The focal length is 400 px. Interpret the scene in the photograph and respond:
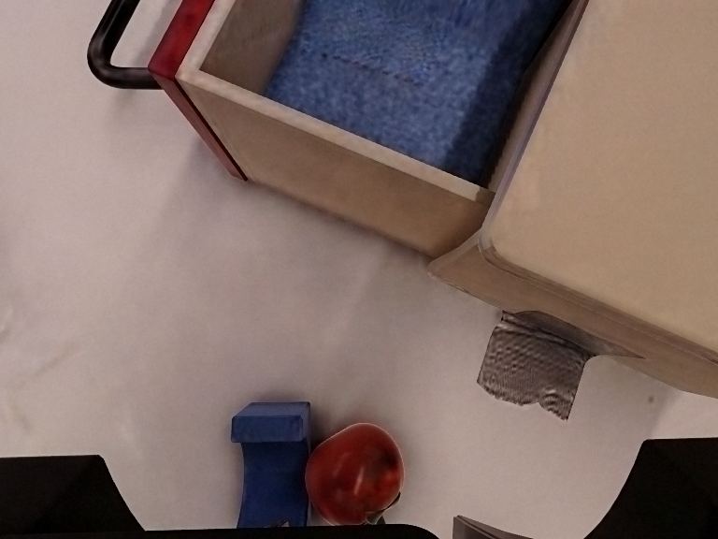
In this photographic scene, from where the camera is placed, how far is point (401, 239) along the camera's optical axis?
197mm

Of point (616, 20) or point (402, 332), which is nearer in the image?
point (616, 20)

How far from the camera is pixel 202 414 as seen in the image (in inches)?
7.69

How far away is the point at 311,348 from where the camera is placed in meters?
0.200

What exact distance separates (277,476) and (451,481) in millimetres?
82

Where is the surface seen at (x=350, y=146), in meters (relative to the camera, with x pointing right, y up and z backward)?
(-0.003, 0.037, -0.121)

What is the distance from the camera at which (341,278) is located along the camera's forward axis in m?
0.204

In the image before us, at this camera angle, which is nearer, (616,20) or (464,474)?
(616,20)

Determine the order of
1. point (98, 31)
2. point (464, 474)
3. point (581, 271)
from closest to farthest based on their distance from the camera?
1. point (581, 271)
2. point (98, 31)
3. point (464, 474)

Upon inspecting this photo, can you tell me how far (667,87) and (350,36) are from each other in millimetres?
120

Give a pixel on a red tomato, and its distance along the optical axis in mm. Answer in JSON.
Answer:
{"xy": [343, 479], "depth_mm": 154}

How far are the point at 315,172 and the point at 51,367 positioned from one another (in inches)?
6.44

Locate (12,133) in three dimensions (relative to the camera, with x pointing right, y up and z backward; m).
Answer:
(-0.181, 0.071, -0.212)

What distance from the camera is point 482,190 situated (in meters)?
0.120

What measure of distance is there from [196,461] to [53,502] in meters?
0.171

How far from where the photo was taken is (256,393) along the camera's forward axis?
19.7 centimetres

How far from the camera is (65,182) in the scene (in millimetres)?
209

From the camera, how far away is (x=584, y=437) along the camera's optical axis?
0.196 meters
